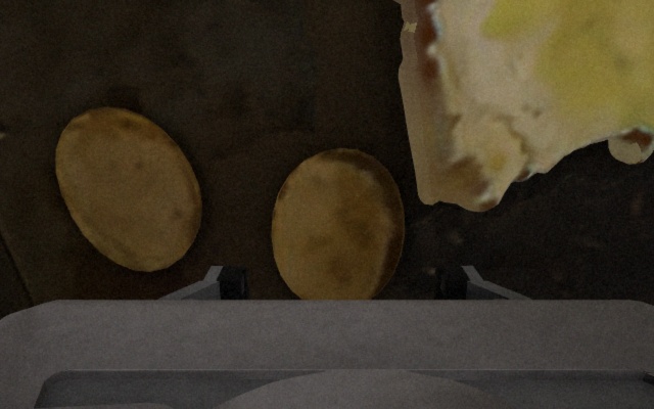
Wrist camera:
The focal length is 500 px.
(1) What's the z-distance of the brown patty at pixel column 319, row 252 from the camera in centimetres?
Solution: approx. 26.7 cm
(2) What's the depth of the spot at pixel column 639, row 337 in this frame in centimetres?
Solution: approx. 13.4 cm
(3) How much distance separates the camera from the spot at pixel column 438, row 311 in centimetres?
Solution: approx. 14.7 cm
